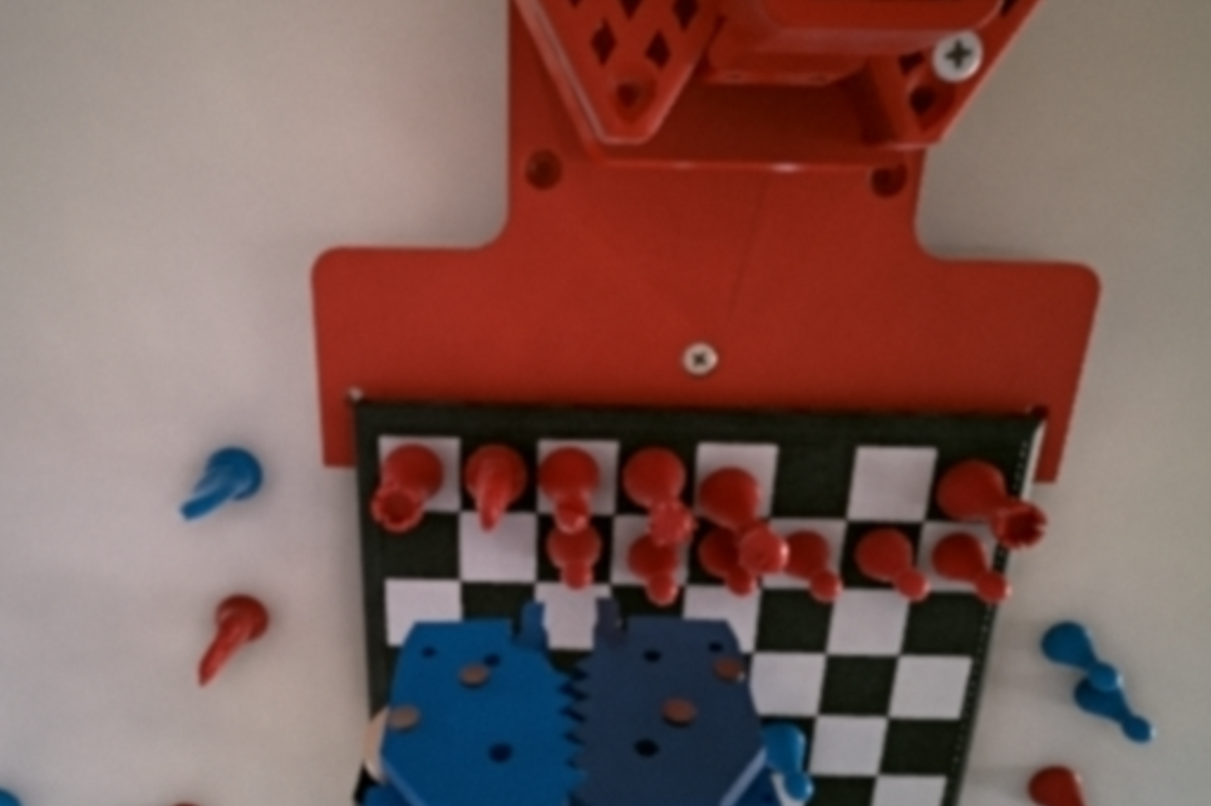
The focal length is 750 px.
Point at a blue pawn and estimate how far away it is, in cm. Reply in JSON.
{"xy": [778, 752], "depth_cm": 22.4}
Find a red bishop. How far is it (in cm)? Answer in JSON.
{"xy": [1058, 790], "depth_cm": 25.0}
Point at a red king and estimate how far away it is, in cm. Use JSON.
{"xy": [716, 491], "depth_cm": 20.2}
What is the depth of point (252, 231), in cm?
20.6
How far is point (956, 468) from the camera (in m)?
0.205
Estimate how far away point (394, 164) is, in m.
0.201
